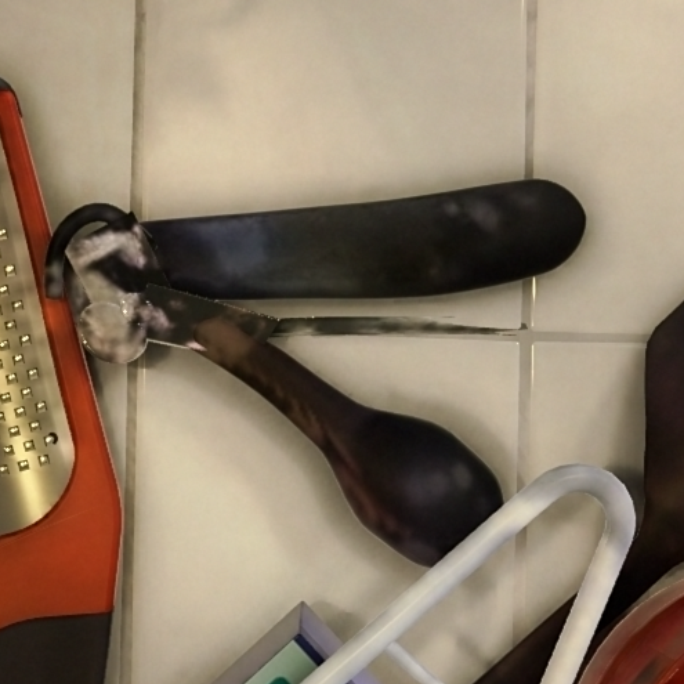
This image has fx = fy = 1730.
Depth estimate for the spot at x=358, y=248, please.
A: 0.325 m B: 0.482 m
B: 0.482 m

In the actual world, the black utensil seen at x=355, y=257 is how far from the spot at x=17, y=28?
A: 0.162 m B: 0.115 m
B: 0.115 m

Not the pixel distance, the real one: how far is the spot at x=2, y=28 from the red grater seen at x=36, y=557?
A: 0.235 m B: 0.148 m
B: 0.148 m

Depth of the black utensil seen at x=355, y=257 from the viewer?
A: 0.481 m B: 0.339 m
A: 0.481 m

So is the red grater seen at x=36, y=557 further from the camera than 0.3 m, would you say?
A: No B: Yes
B: Yes

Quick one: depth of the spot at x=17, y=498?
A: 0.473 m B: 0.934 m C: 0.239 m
A: 0.473 m

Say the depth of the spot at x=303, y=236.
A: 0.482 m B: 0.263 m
A: 0.482 m

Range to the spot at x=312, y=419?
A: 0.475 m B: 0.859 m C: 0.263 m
A: 0.475 m

